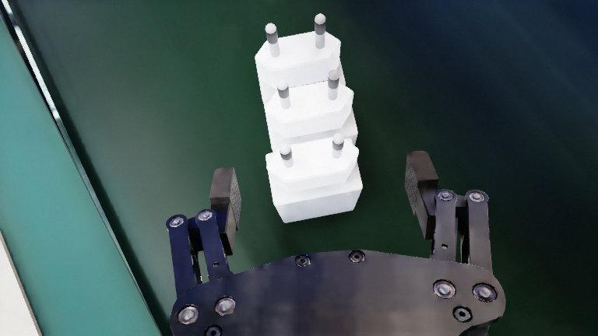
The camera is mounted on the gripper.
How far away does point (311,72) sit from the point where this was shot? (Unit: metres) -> 0.180 m.
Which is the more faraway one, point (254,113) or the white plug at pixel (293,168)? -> Point (254,113).
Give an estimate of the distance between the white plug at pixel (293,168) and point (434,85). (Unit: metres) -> 0.119 m.
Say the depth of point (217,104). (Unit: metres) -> 0.243 m.
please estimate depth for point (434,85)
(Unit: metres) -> 0.240 m.
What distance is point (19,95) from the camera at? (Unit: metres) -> 0.236 m.
